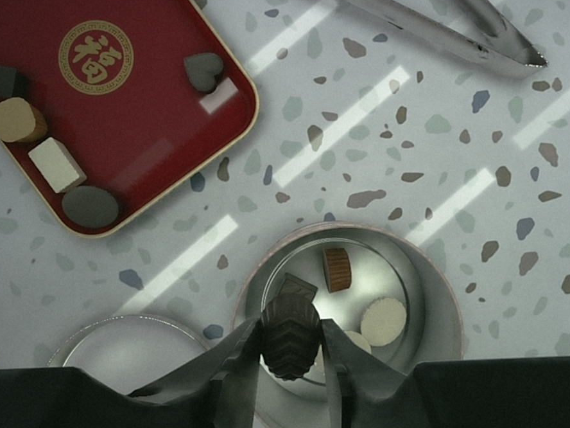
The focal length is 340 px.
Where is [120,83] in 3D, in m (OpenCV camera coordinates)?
(-0.122, -0.097, 0.259)

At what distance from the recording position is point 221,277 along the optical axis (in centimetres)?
25.7

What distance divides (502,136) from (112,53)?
301 mm

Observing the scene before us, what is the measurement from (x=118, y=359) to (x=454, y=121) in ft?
1.02

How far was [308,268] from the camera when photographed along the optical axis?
24.8 cm

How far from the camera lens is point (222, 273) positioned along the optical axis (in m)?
0.26

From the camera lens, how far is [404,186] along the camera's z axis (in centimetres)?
25.2

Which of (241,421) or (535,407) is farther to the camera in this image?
(241,421)

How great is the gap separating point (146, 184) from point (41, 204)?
0.08 metres

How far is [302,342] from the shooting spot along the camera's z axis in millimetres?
134

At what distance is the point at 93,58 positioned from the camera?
0.26 m

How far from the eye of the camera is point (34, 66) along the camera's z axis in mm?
262

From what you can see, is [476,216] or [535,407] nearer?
[535,407]

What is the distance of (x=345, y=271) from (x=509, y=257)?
0.434 ft

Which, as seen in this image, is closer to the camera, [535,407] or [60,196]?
[535,407]

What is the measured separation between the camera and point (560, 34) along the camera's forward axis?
0.817 feet

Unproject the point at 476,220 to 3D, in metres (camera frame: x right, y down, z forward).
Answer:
(0.146, 0.005, 0.250)
